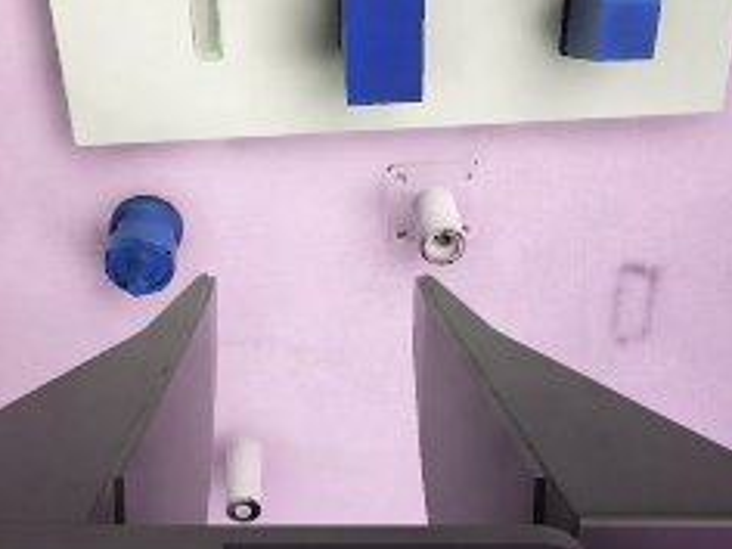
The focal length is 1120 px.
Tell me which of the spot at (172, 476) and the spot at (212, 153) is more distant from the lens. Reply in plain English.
Between the spot at (172, 476) and the spot at (212, 153), the one lying at greater depth is the spot at (212, 153).
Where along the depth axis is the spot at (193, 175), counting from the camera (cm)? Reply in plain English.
As far as I can tell, the spot at (193, 175) is 21.4 cm from the camera.
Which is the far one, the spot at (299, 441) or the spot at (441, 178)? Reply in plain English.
Of the spot at (299, 441) and the spot at (441, 178), the camera is farther from the spot at (299, 441).
